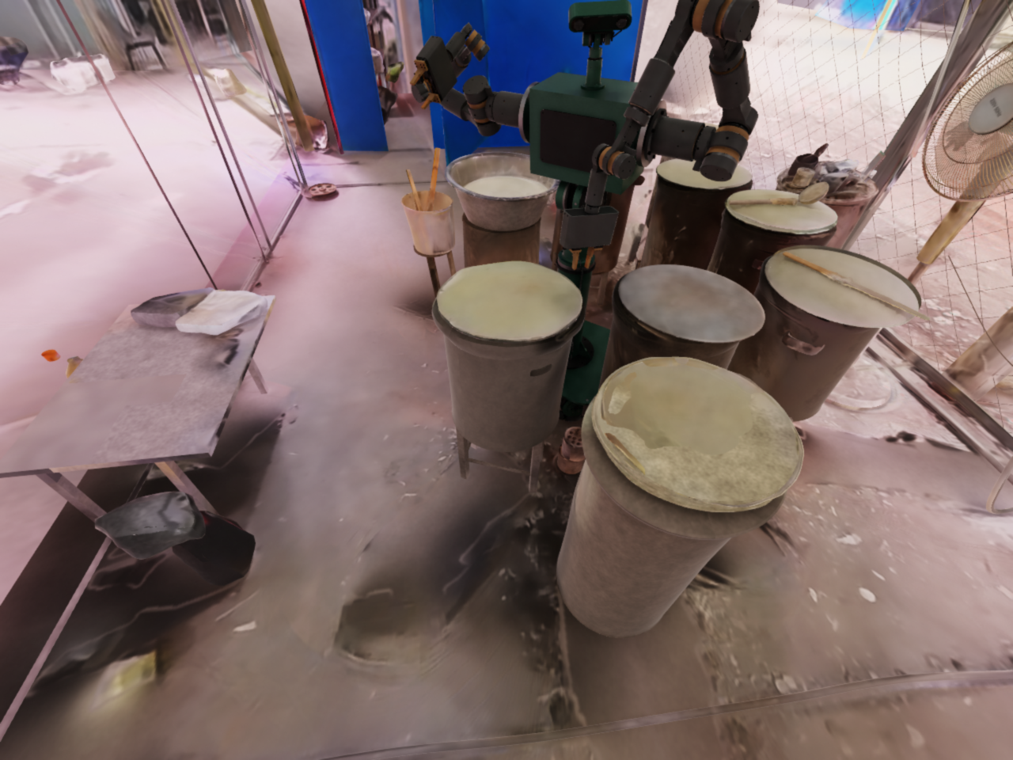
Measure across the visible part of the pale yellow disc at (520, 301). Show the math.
Actual size ~ 39.9 cm
Endpoints: (436, 301), (582, 301)
Size in pixels = 582 - 436 = 146 px
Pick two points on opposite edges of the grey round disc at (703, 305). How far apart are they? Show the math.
Actual size ~ 39.6 cm
Endpoints: (619, 285), (764, 321)
Size in pixels = sqrt((764 - 619)**2 + (321 - 285)**2) = 149 px
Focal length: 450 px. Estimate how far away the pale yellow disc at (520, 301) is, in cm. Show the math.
Depth = focal length * actual size / size in pixels = 450 * 39.9 / 146 = 123.0 cm
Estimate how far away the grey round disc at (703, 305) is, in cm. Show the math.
Depth = focal length * actual size / size in pixels = 450 * 39.6 / 149 = 119.6 cm
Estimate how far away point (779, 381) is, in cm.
146.5
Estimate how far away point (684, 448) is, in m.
0.888
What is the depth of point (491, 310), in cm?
118.7
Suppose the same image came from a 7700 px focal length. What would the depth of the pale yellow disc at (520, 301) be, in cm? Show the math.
Depth = focal length * actual size / size in pixels = 7700 * 39.9 / 146 = 2104.3 cm
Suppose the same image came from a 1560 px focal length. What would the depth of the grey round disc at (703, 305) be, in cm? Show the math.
Depth = focal length * actual size / size in pixels = 1560 * 39.6 / 149 = 414.6 cm
